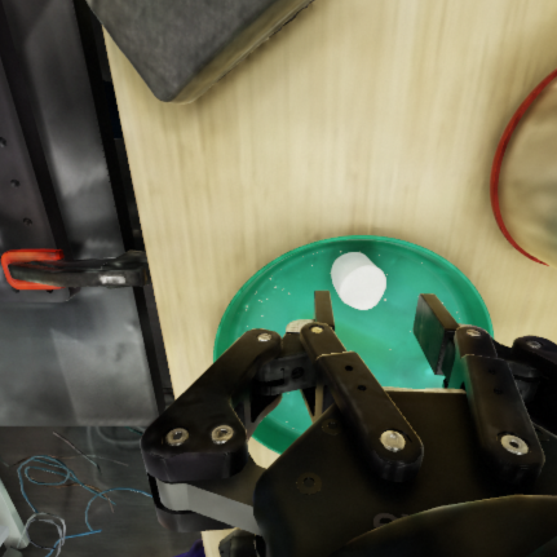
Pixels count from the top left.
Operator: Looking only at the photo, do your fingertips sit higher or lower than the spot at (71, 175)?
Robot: lower
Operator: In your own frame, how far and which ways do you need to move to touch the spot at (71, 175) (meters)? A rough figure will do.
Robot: left by 0.20 metres / up by 0.05 metres / forward by 0.10 metres
